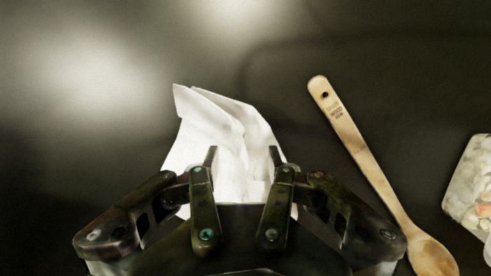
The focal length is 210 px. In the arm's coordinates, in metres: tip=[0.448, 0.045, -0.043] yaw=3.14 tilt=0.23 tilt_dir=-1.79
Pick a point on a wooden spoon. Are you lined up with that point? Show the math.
Wooden spoon: at (436, 255)
Spot straight below the gripper: (241, 146)
Offset right in the image ≈ 0.229 m
Offset up in the image ≈ -0.135 m
Image right, in the arm's axes = (cos(yaw), sin(yaw)) = (cos(3.14), sin(3.14)) = (-1.000, 0.002)
Image up, in the arm's axes = (-sin(yaw), cos(yaw)) = (-0.002, -1.000)
Move = offset right * image right + offset up * image up = 0.229 * (-1.000, 0.002) + (-0.135) * (-0.002, -1.000) = (-0.229, 0.135) m
New position = tip + move = (0.448, 0.045) + (-0.229, 0.135) = (0.219, 0.180) m
Length of the move = sqrt((-0.229)^2 + 0.135^2) = 0.266 m
Lined up (within 0.02 m)? 0.266 >= 0.02, so no
